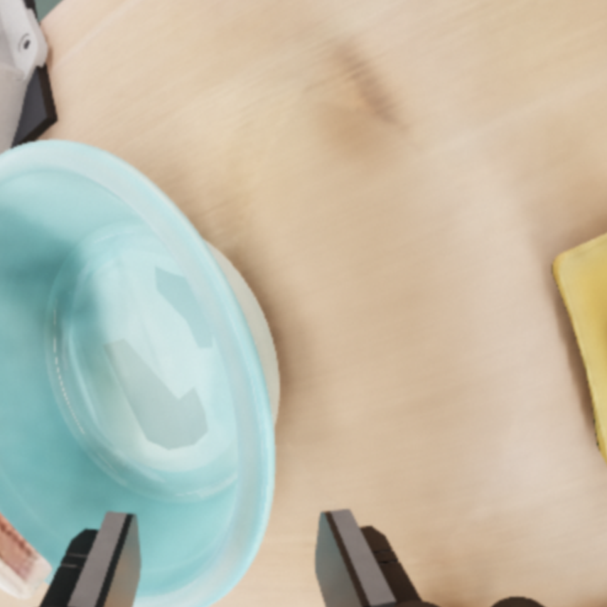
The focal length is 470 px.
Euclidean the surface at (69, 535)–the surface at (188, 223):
20.6 centimetres.
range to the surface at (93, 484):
26.5 centimetres.
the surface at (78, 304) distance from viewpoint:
27.6 centimetres.
